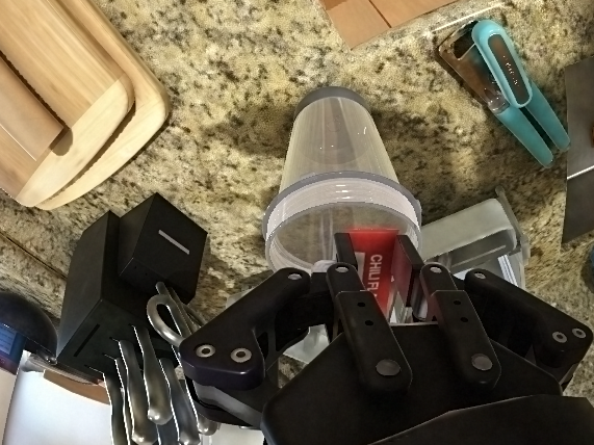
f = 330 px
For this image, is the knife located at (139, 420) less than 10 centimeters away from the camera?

No

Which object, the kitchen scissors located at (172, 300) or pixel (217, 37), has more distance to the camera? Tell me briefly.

Farther: the kitchen scissors located at (172, 300)

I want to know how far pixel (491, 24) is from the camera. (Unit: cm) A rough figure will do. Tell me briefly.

About 18 centimeters from the camera.

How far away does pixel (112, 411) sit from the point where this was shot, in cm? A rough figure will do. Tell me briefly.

Its depth is about 26 centimeters.

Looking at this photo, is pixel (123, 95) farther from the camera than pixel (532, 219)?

No

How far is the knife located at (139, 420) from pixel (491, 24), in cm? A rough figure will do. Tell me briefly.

Just about 41 centimeters.

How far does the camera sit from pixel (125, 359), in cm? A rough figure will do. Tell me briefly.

I'd estimate 28 centimeters.

